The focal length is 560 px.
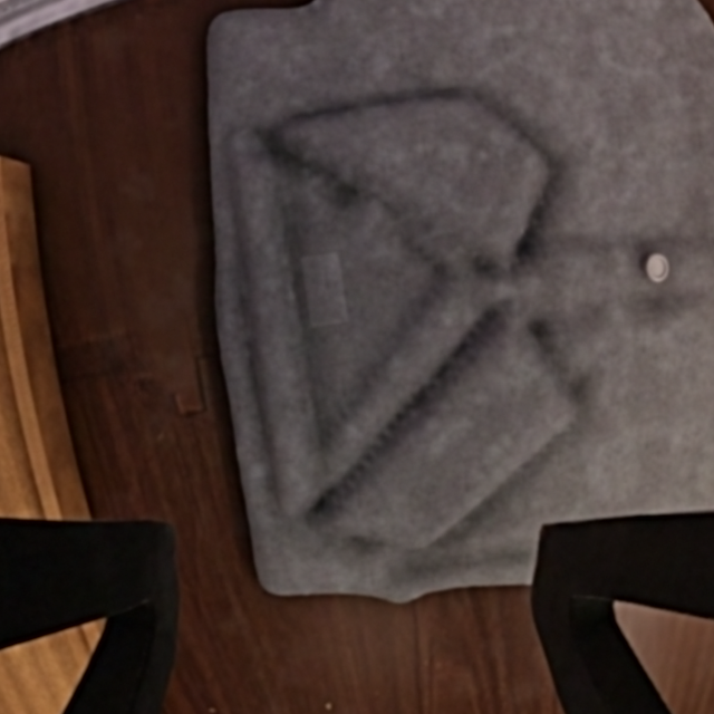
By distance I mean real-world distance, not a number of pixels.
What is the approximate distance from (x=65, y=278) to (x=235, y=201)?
3.49 inches

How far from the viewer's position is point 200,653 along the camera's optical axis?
24.6cm

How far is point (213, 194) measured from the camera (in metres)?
0.20

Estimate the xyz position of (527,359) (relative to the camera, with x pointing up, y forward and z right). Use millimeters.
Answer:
(-1, 197, 62)

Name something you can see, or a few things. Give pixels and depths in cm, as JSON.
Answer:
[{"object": "gray folded shirt", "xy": [543, 326], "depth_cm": 20.8}, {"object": "wooden tray", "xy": [32, 350], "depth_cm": 20.4}]

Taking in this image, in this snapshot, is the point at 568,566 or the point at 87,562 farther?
the point at 568,566

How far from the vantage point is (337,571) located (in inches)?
8.53

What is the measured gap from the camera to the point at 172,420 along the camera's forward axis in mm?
227

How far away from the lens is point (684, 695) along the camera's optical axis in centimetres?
26.3

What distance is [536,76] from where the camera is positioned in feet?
0.62

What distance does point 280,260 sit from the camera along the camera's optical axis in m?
0.20

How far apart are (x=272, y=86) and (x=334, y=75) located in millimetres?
23

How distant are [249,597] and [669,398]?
0.21 meters

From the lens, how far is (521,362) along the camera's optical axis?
0.20 meters

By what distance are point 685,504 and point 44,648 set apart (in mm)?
327

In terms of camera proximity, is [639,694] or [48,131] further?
[48,131]

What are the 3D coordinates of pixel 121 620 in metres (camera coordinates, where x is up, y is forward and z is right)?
(-0.035, 0.064, -0.031)

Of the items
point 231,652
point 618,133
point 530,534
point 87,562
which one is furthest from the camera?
point 231,652
